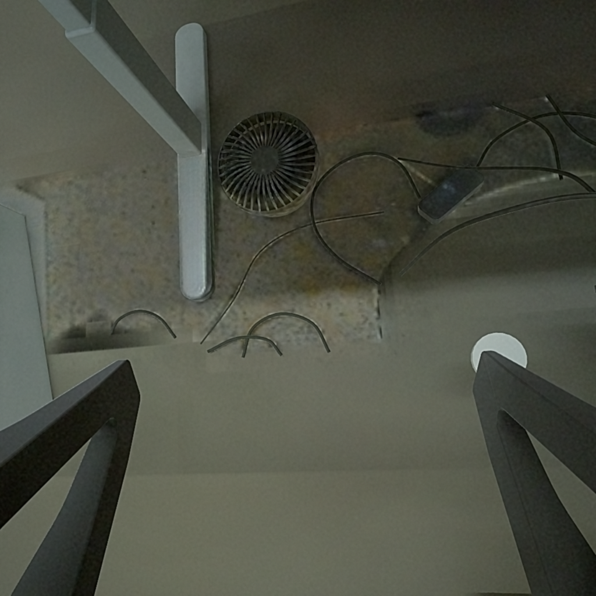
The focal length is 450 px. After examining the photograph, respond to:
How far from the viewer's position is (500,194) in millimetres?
841

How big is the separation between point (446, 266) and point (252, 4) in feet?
2.554

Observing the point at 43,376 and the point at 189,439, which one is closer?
the point at 189,439

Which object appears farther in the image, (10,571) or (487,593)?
(10,571)

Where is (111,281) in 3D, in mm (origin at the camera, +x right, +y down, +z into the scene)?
(-416, -37, 1001)

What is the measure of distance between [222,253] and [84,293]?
33.8cm

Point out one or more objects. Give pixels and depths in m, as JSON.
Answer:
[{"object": "fan", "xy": [283, 151], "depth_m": 0.864}]

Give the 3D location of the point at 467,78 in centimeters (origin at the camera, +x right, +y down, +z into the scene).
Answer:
(34.0, -44.1, 90.3)

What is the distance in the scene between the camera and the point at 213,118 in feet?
3.363

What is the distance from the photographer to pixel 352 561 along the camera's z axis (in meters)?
0.774

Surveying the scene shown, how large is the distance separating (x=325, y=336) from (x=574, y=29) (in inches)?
30.23

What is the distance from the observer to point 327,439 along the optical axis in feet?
2.705

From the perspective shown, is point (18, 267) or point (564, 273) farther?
point (18, 267)

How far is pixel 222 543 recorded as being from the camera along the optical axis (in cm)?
83.1

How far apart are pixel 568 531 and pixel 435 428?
741 mm

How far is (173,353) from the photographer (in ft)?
3.053

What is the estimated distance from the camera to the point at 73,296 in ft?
3.333

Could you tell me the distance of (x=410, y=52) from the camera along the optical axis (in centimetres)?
94.4
